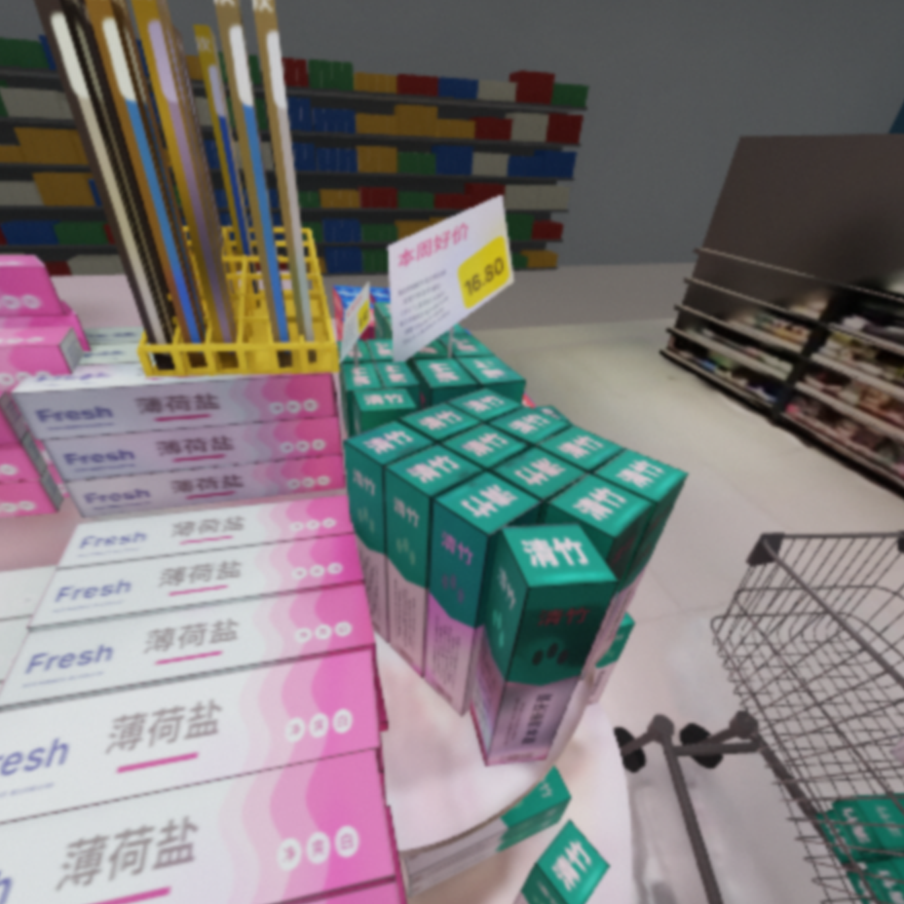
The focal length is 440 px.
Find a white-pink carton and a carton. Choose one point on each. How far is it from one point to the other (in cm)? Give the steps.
White-pink carton: at (264, 516), depth: about 39.6 cm
Carton: at (531, 687), depth: about 29.4 cm
Offset in the image plane: about 23.6 cm
Depth offset = 39.6 - 29.4 = 10.2 cm
Distance = sqrt(offset in the image plane^2 + depth offset^2) = sqrt(23.6^2 + 10.2^2) = 25.7 cm
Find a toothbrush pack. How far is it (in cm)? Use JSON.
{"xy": [183, 138], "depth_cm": 27.4}
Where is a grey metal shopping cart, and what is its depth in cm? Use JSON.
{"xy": [627, 742], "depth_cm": 112.6}
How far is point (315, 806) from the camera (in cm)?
22.7
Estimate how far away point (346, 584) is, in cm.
34.0
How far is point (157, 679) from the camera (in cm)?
27.6
